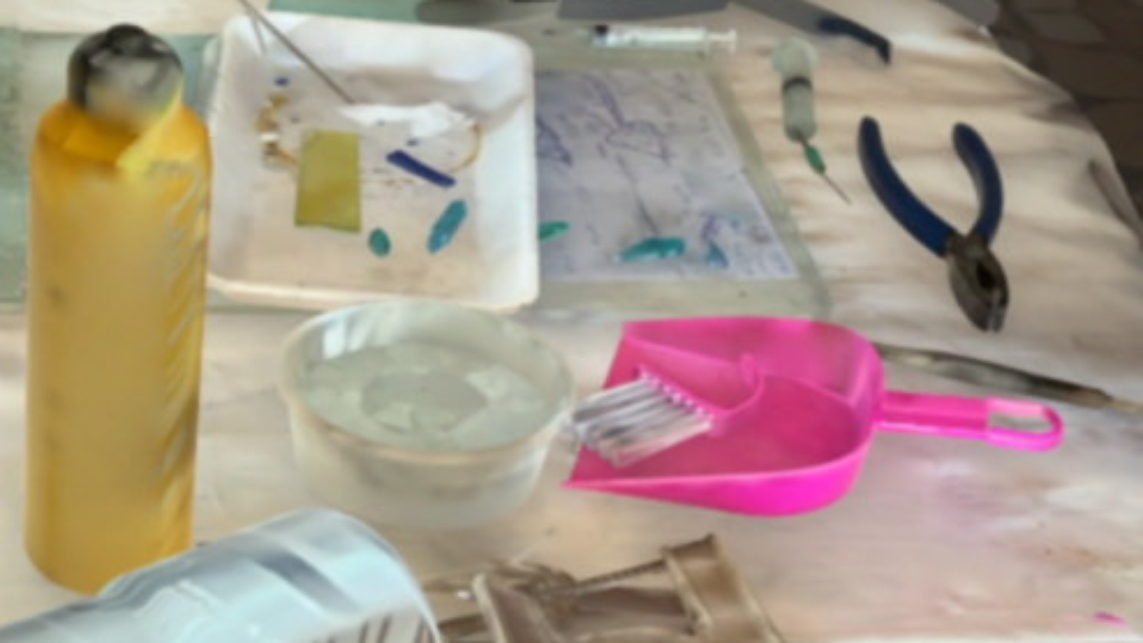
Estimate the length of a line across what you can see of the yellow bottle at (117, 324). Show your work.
True size ≈ 6.1 cm
Endpoints: (27, 320), (203, 328)
Size in the image = √((203 - 27)² + (328 - 320)²) = 176 px
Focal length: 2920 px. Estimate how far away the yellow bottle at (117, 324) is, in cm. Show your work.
Depth = focal length × true size / size in the image = 2920 × 6.1 / 176 = 101.2 cm
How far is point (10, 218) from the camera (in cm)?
128.1
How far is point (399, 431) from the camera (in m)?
1.171
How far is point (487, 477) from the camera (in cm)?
111.0
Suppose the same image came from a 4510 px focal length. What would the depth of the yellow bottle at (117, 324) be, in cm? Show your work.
Depth = focal length × true size / size in the image = 4510 × 6.1 / 176 = 156.3 cm
